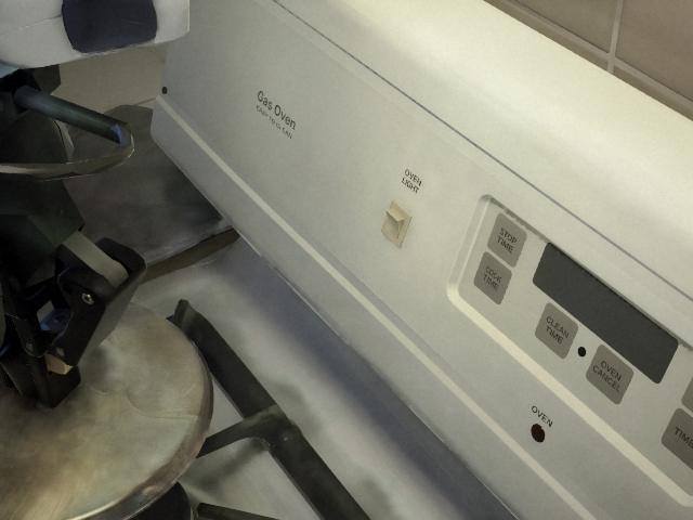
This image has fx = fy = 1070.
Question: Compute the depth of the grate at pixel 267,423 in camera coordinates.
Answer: 24.7 inches

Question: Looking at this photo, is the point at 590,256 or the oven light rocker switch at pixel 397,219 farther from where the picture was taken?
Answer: the oven light rocker switch at pixel 397,219

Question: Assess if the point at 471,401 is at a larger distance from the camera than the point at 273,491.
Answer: no

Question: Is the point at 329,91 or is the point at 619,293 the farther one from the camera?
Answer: the point at 329,91

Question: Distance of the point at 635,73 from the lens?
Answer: 19.8 inches

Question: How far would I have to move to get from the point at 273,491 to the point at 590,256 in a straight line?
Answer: 11.8 inches

